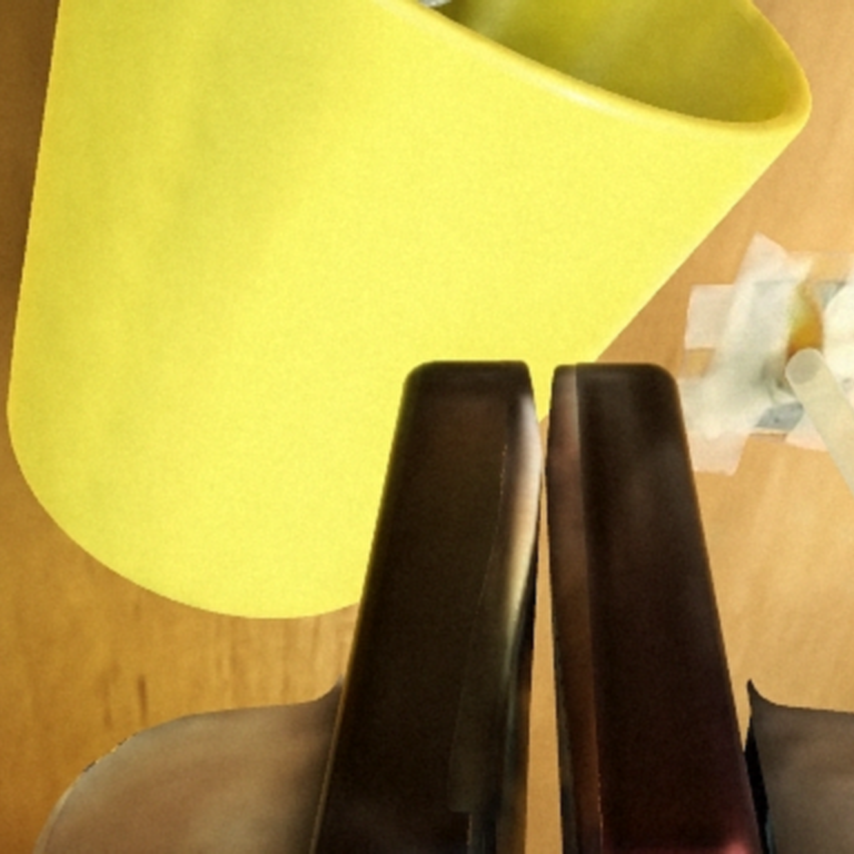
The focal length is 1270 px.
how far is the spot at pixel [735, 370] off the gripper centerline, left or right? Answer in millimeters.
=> Right 32 millimeters.
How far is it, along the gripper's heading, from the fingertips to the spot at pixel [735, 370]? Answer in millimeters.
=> 123 millimeters.
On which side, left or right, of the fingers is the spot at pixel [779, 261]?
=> Right.
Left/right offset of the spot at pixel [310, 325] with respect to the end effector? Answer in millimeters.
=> Left 22 millimeters.
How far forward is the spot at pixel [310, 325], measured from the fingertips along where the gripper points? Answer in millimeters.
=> 36 millimeters.
